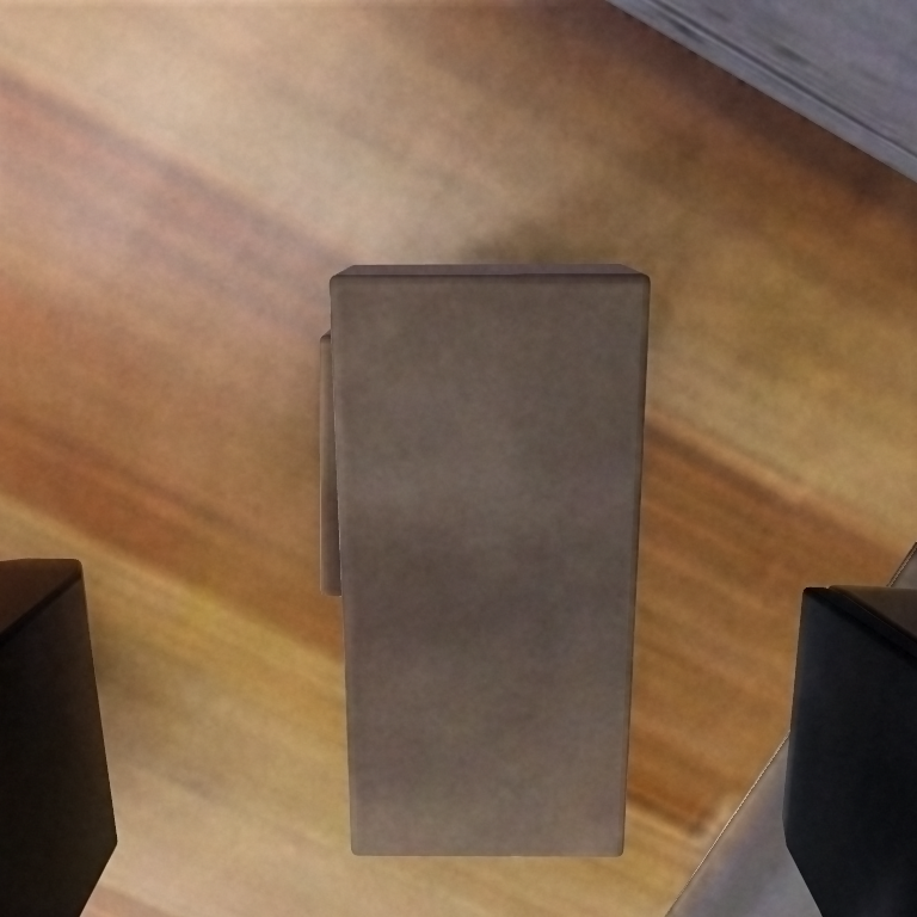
Distance between end-effector fingertips and the rectangular block @ (499, 542)? (Unit: centimetres) Roughly is fine. -> 2
Within 4cm, is the end effector aimed at point (905, 436)? -> no
pointing at point (886, 211): required horizontal and vertical move
(Unit: centimetres) Roughly is fine. Use signs: + is right and up. -> (6, 4)
In a straight line, how far is point (370, 511) from the fingertips? (Unit: centimetres) Roughly is fine. -> 2
